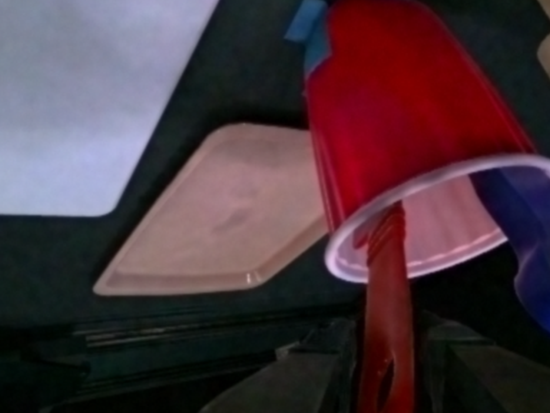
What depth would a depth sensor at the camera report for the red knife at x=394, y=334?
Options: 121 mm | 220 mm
121 mm

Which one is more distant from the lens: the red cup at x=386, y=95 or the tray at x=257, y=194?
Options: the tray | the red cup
the tray

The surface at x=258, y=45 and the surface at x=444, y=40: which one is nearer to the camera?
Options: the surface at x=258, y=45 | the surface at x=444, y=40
the surface at x=444, y=40

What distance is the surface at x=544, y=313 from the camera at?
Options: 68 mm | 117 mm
117 mm

